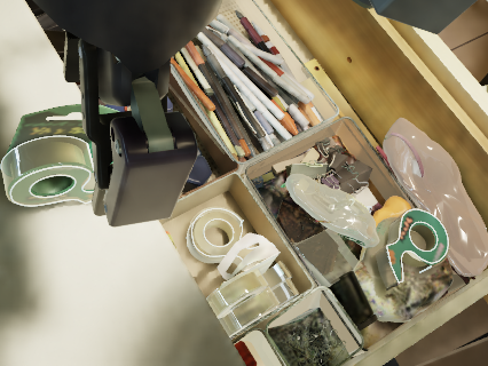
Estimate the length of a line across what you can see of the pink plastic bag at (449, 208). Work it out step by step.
Physical size ~ 17.8 cm
Opposite edges: (394, 122), (486, 267)
Apparent size = sqrt((486 - 394)**2 + (267 - 122)**2) = 172 px
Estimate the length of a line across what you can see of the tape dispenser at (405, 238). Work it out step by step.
Physical size ~ 6.0 cm
Opposite edges: (395, 218), (422, 272)
Apparent size = sqrt((422 - 395)**2 + (272 - 218)**2) = 60 px
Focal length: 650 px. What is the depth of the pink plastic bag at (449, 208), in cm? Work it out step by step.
Distance = focal length * physical size / apparent size = 650 * 17.8 / 172 = 67.3 cm
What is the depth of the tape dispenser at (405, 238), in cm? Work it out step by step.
Distance = focal length * physical size / apparent size = 650 * 6.0 / 60 = 65.0 cm
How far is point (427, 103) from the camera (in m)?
0.69
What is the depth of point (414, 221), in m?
0.66
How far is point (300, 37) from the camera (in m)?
0.85
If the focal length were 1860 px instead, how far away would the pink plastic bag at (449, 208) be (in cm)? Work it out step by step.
Distance = focal length * physical size / apparent size = 1860 * 17.8 / 172 = 192.5 cm
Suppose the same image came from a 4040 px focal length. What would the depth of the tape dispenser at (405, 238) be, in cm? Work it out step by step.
Distance = focal length * physical size / apparent size = 4040 * 6.0 / 60 = 404.0 cm
